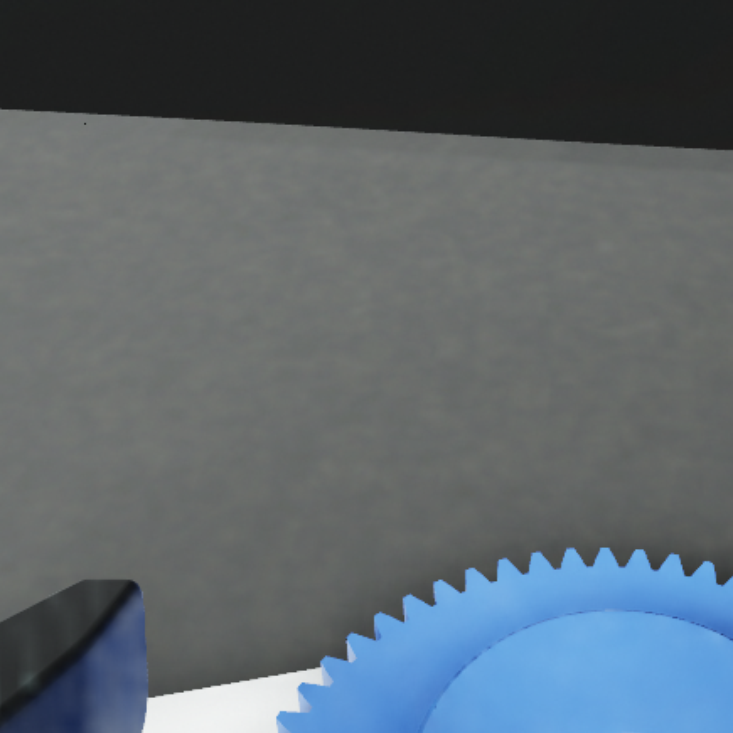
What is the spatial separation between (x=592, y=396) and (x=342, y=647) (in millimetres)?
45

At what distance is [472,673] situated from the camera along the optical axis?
12.3cm

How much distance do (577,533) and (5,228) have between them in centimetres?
9.3

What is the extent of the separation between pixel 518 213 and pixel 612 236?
0.045 feet

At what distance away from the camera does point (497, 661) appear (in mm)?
124

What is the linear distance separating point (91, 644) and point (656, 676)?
0.157ft

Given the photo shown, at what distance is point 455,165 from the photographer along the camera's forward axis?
21.8cm

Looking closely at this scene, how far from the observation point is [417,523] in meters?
0.169

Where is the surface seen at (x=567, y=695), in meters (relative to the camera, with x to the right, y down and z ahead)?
(0.016, 0.026, 0.121)

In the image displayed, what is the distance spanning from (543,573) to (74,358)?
0.246ft

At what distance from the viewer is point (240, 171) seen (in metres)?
0.219

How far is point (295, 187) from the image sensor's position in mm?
216

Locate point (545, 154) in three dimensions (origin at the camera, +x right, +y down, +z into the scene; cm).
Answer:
(2.6, -3.1, 21.9)

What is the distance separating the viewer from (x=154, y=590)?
6.49 inches

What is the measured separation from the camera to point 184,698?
5.80 inches

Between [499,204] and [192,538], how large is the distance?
6.9cm

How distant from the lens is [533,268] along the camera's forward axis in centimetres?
20.0

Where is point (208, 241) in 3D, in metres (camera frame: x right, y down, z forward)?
(-0.021, -0.017, 0.208)
